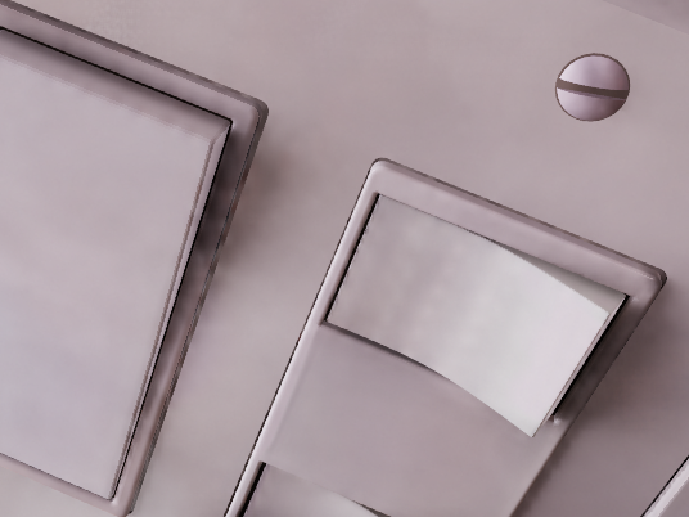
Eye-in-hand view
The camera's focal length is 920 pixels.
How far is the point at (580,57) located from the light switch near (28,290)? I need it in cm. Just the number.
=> 6.9
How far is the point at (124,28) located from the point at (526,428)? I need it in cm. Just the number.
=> 6.2
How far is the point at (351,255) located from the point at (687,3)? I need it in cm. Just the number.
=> 4.2
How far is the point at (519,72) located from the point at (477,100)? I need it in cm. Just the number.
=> 0.5
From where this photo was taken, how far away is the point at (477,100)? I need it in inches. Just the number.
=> 3.7
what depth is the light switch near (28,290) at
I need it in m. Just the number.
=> 0.111
